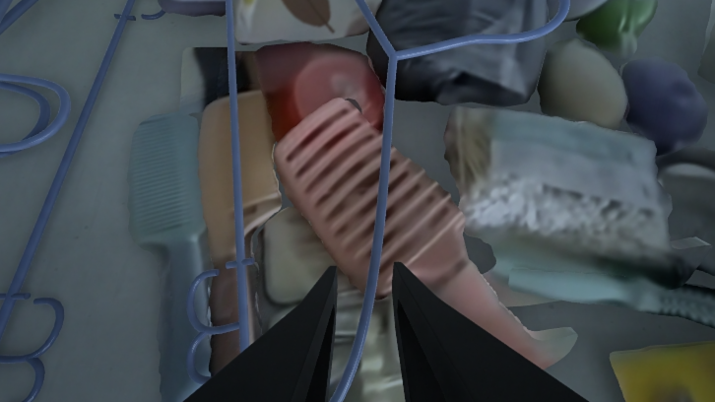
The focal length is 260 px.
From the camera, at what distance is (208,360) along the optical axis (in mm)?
144

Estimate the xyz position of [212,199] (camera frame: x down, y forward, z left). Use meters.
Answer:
(-0.001, 0.170, 0.092)

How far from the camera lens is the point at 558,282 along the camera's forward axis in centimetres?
15.0

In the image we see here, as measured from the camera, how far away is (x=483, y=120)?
177mm

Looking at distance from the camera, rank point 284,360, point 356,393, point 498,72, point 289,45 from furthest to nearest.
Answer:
1. point 289,45
2. point 498,72
3. point 356,393
4. point 284,360

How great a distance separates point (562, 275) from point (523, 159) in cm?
7.2

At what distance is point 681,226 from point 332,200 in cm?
22.7

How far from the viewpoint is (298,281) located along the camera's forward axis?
0.159m

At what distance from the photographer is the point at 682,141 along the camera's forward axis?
7.16 inches

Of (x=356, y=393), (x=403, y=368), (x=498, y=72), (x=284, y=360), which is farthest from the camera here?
(x=498, y=72)

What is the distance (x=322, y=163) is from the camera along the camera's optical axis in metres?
0.168

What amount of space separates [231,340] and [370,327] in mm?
76

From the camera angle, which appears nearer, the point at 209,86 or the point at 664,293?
the point at 664,293

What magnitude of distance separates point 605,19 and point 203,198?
34.0 centimetres

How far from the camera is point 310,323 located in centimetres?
6.5

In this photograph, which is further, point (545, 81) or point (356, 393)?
point (545, 81)

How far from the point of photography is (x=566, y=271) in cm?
15.4

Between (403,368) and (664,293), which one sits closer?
(403,368)

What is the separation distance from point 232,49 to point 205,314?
17.5cm

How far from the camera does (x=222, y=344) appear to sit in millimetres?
143

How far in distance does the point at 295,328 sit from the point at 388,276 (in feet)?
0.302

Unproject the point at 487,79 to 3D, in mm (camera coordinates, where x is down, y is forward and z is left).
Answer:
(-82, 177, -88)

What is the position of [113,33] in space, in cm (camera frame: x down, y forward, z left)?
(-14.2, 22.9, 20.6)
